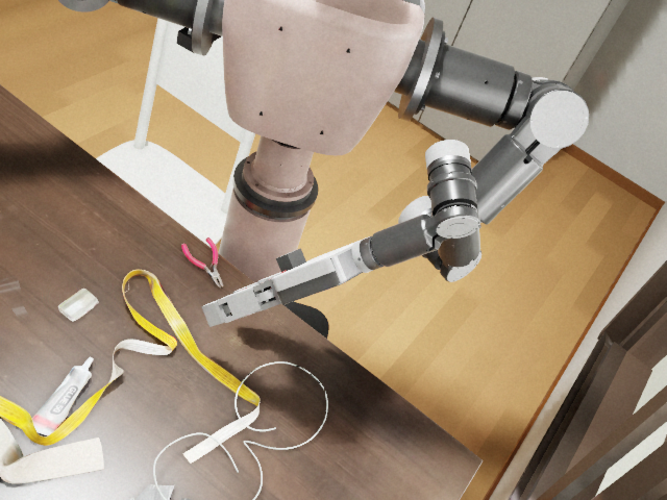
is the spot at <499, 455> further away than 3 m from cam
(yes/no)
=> No
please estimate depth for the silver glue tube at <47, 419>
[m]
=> 1.041
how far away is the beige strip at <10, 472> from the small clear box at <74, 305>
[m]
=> 0.292
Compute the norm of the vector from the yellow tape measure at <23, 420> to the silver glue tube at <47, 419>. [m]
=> 0.032
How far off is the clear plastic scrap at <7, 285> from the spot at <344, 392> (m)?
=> 0.587
